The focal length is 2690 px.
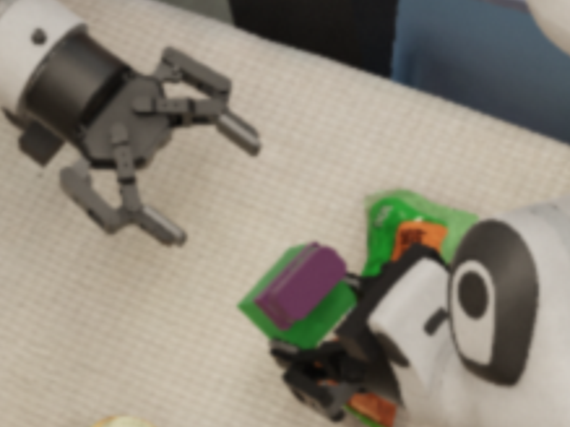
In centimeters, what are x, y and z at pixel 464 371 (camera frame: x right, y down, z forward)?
(12.2, 10.7, 183.3)

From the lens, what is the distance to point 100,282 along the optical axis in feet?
7.245

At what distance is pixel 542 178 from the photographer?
7.215ft

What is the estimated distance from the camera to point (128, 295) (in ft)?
7.214

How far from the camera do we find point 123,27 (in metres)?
2.327

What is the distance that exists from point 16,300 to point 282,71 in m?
0.300

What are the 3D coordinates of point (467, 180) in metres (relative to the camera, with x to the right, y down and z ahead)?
(0.149, -0.027, 2.206)

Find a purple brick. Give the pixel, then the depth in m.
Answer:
[298,300], 1.968 m

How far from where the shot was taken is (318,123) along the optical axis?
2.252 m

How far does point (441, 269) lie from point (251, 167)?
412 mm

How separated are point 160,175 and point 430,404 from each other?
0.468 m

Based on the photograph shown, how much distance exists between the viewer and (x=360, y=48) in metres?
2.525

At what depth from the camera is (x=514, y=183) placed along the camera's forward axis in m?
2.200

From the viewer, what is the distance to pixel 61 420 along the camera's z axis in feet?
7.046
